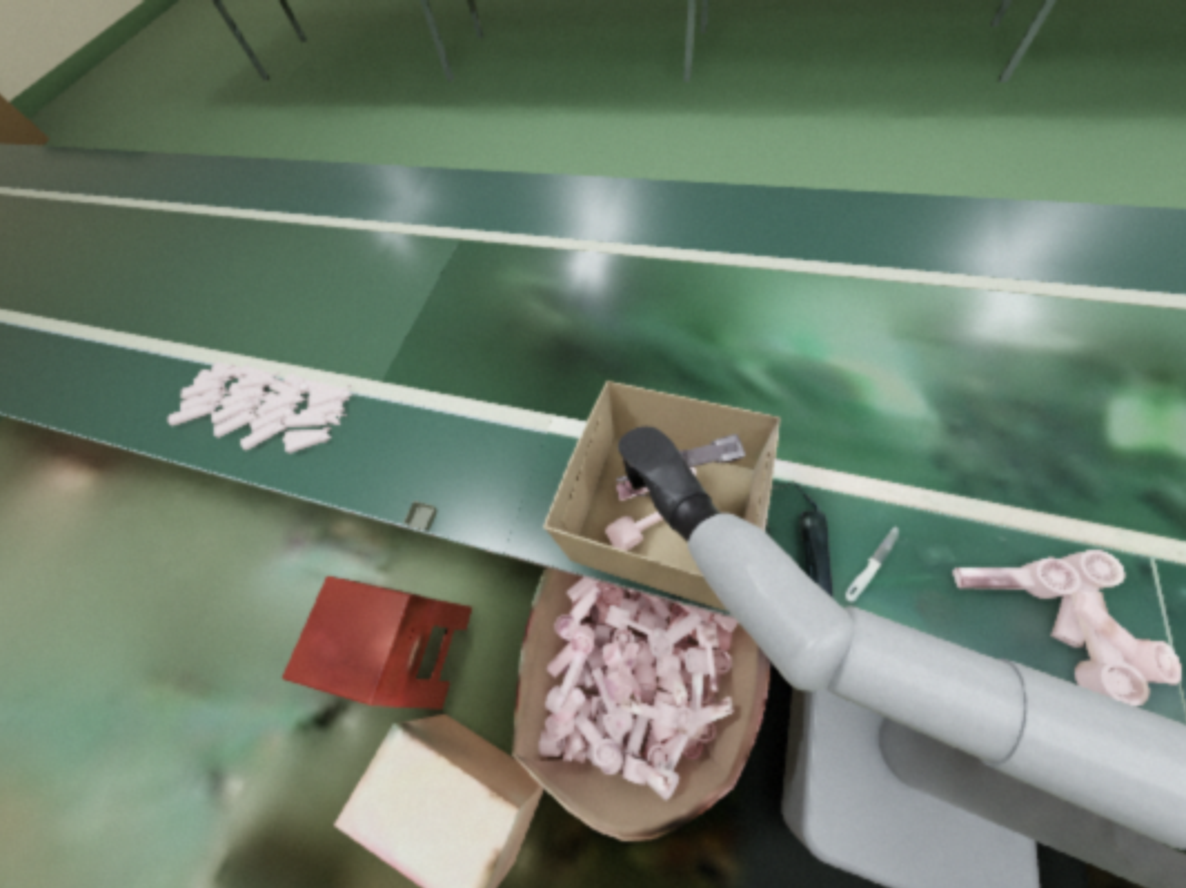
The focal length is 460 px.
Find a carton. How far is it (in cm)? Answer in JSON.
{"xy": [448, 840], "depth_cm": 109.2}
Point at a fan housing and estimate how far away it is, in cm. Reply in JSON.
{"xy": [1169, 671], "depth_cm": 70.8}
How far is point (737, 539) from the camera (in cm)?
50.8
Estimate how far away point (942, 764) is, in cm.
88.4
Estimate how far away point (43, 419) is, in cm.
135.7
